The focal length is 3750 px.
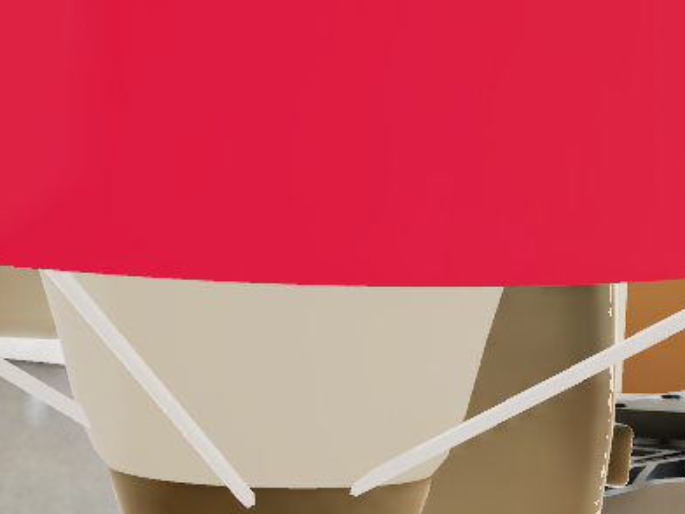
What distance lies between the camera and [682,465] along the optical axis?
879 mm

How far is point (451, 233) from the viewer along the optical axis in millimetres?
382

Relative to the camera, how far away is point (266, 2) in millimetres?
381

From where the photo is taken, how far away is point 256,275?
1.246ft

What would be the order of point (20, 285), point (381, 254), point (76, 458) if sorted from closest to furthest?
1. point (381, 254)
2. point (20, 285)
3. point (76, 458)

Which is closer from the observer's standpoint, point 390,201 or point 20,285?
point 390,201

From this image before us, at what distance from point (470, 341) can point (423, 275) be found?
0.254 ft

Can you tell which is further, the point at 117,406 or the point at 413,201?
the point at 117,406

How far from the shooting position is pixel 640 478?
2.823 ft

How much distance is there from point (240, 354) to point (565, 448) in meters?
0.36

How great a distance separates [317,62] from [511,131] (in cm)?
2.1

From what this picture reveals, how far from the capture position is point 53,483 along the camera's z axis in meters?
1.45

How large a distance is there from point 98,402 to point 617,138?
0.10 m

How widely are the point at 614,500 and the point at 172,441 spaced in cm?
41.0

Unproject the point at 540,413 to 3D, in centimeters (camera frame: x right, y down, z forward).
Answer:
(4.3, 3.4, 80.3)

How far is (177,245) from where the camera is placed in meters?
0.38

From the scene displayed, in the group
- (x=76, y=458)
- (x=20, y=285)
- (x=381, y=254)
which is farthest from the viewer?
(x=76, y=458)

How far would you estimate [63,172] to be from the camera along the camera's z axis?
1.253 ft

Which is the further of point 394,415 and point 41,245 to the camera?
point 394,415

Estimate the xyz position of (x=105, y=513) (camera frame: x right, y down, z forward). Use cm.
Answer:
(-9.1, 9.9, 144.5)

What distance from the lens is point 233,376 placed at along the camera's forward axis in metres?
0.45

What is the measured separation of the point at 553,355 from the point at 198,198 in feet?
1.40

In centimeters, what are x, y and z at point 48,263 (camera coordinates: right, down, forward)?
(-3.0, 0.1, 38.2)
